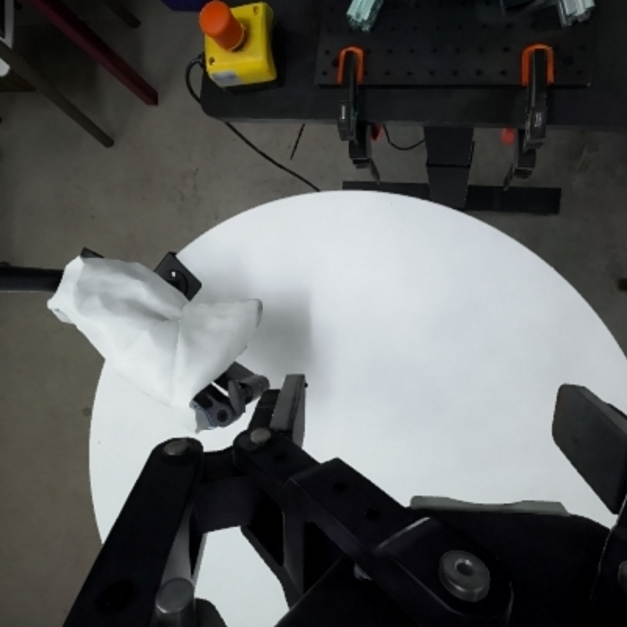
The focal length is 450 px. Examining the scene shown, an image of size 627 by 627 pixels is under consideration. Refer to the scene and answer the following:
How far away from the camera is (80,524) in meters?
1.71

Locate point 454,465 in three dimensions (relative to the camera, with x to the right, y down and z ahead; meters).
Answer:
(0.206, 0.220, 0.663)

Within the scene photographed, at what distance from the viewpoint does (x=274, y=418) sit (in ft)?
0.40

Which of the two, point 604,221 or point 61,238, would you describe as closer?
point 604,221

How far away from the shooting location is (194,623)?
0.234ft

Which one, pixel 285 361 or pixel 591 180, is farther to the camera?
pixel 591 180

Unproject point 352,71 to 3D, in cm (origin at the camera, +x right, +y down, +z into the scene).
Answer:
(4.5, -27.8, 50.9)

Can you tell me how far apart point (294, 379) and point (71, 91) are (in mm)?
1939

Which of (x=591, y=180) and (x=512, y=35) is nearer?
(x=512, y=35)

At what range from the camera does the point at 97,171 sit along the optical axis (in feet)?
5.37

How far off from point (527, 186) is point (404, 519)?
4.537 feet

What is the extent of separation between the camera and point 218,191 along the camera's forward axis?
151.6 cm

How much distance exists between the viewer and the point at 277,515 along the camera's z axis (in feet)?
0.37

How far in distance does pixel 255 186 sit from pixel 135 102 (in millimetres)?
558

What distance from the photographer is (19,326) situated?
175.1cm

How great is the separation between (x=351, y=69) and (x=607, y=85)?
27.3 cm

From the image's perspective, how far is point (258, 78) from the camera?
53.6cm
